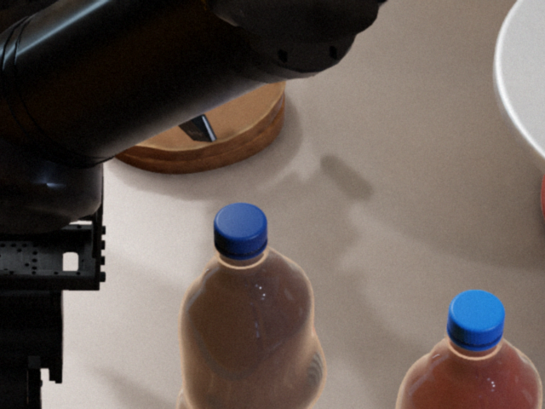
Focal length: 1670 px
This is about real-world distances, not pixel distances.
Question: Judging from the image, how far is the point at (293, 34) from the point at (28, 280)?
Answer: 0.36m.

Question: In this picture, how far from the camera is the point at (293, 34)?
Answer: 0.61m.

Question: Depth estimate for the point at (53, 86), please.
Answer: 0.73m.

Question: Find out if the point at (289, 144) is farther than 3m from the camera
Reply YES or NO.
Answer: NO.

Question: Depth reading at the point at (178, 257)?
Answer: 1.21m.

